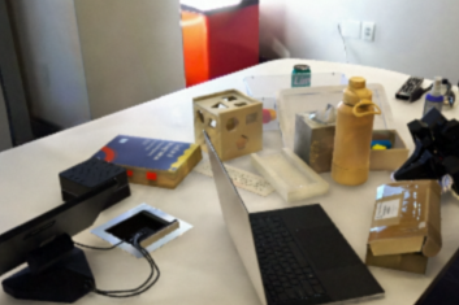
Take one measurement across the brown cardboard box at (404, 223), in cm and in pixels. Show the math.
Real span: about 14.5 cm
Endpoints: (371, 218), (440, 229)
Span in the image = sqrt((440 - 371)^2 + (229 - 218)^2) = 70 px
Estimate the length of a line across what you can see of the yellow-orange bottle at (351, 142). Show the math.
Real span: about 8.7 cm
Endpoints: (334, 141), (370, 145)
Span in the image = sqrt((370 - 334)^2 + (145 - 141)^2) = 36 px
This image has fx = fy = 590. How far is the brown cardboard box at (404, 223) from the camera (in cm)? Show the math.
Depth = focal length * real span / span in the image = 590 * 14.5 / 70 = 122.2 cm
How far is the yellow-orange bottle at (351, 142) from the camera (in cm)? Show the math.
Depth = focal length * real span / span in the image = 590 * 8.7 / 36 = 142.6 cm
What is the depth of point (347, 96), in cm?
137.0
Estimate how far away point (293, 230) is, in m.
1.278
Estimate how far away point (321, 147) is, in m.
1.495
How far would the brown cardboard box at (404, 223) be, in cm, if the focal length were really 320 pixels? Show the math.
Depth = focal length * real span / span in the image = 320 * 14.5 / 70 = 66.3 cm
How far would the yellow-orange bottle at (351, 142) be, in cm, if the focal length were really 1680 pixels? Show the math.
Depth = focal length * real span / span in the image = 1680 * 8.7 / 36 = 406.0 cm
